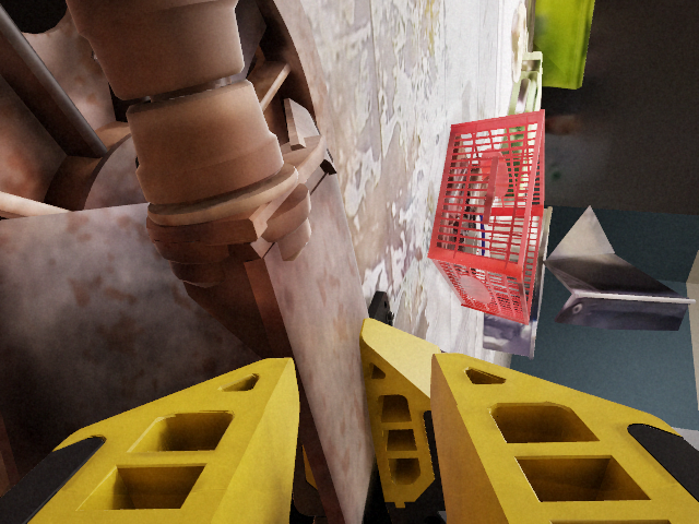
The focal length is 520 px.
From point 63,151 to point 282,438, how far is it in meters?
0.148

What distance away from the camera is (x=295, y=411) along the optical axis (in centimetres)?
9.8

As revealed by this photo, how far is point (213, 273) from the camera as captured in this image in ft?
0.393

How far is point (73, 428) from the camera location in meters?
0.161

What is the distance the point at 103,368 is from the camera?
0.170 meters

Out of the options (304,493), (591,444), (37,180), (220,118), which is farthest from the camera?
(304,493)

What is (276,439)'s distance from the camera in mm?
82

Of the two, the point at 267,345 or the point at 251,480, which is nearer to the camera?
the point at 251,480

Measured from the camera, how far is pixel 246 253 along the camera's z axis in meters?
0.114

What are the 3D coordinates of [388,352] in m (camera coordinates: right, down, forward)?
(0.014, 0.032, 0.185)

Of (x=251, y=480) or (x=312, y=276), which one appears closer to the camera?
(x=251, y=480)

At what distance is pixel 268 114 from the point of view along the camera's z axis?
0.301m

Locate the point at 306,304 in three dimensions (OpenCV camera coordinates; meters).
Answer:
(-0.011, 0.011, 0.136)

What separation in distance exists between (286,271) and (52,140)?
111 mm

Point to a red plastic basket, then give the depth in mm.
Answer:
[488, 163], 959 mm

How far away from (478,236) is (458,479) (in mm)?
961

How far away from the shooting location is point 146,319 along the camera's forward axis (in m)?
0.184

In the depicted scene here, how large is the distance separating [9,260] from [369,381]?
0.390 feet

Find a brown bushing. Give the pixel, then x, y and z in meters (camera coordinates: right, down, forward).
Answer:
(208, 130), at (-0.030, -0.028, 0.111)
